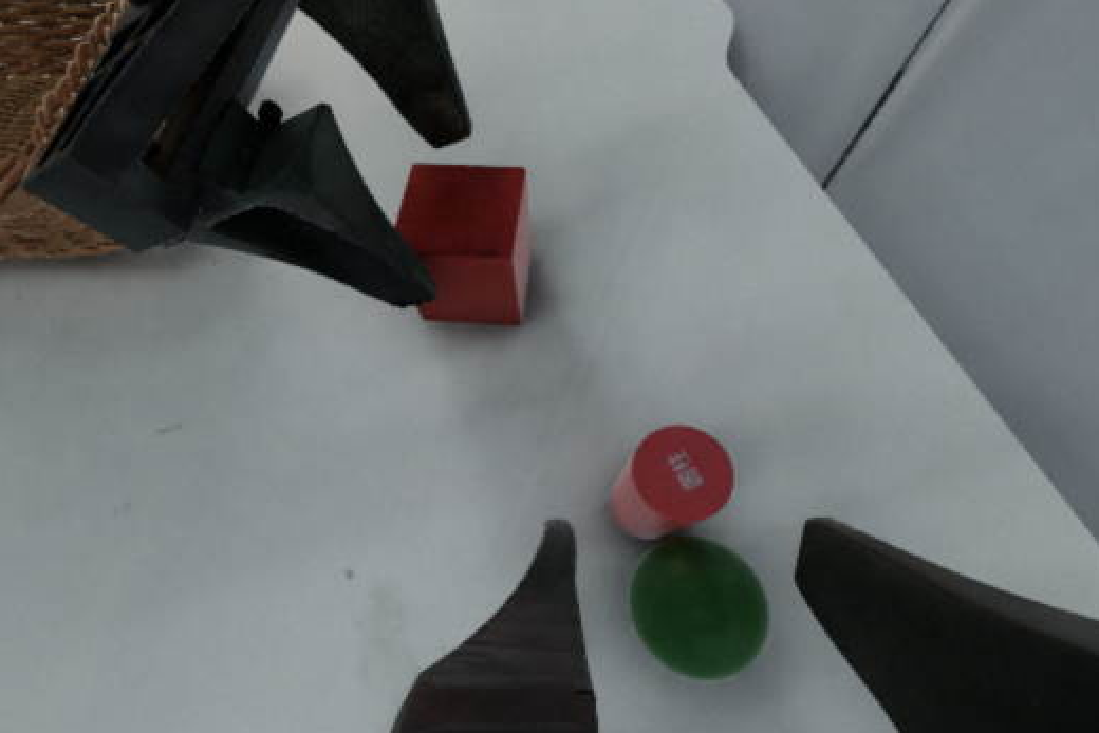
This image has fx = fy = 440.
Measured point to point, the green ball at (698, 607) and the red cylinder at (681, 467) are 41mm apart.
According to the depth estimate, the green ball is 127mm from the camera.
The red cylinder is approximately 28mm in width.
